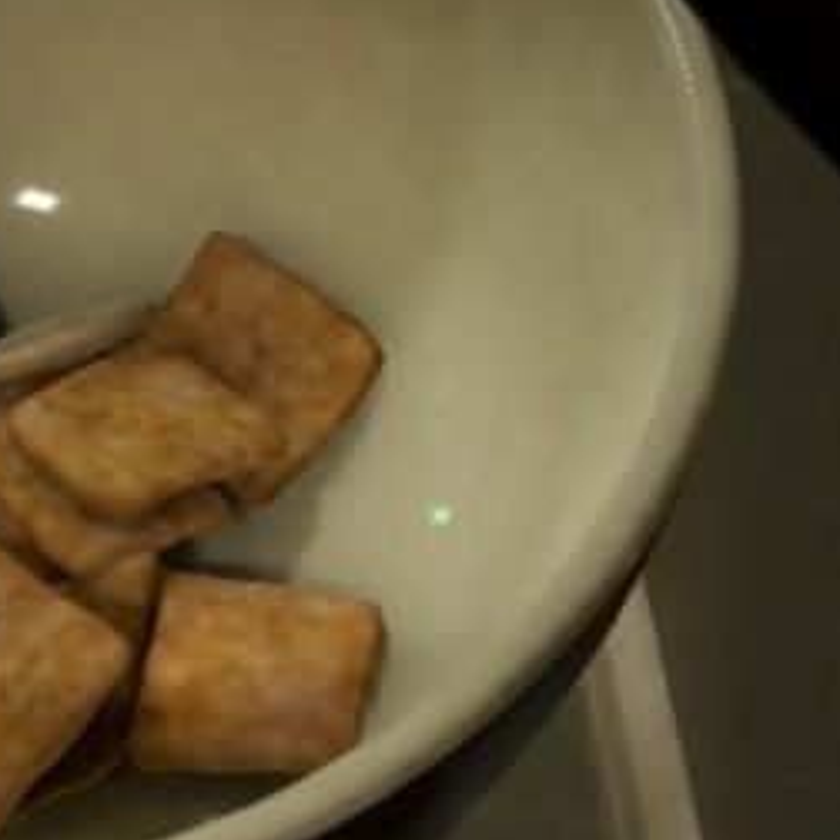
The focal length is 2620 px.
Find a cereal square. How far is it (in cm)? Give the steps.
Pixel: (306, 704)
Endpoints: (144, 665), (368, 702)
Size in pixels = √((368 - 144)² + (702 - 665)²) = 227 px
Actual size ≈ 1.8 cm
Depth = focal length × actual size / size in pixels = 2620 × 1.8 / 227 = 20.8 cm
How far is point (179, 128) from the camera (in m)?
0.23
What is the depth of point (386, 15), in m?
0.21
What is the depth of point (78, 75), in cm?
22.7
